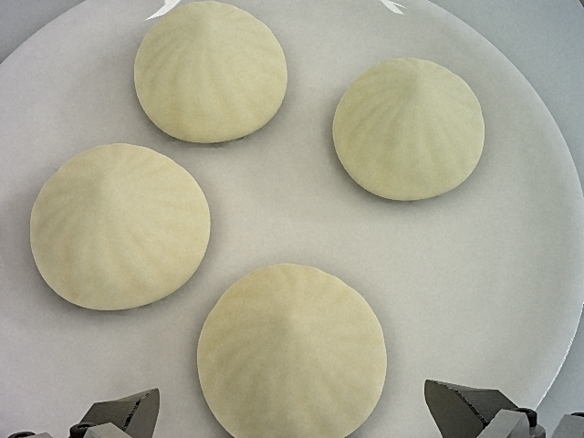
How far is it from the fingertips to the cream baozi near (264, 355) (cm)?
roughly 3.3 cm

How far is it from the fingertips to point (567, 308) (cm)?
roughly 14.4 cm

How far is it from the fingertips to point (446, 160) (cm)?
roughly 14.8 cm

How far is it from the fingertips to point (475, 122) (cm)?
roughly 17.2 cm

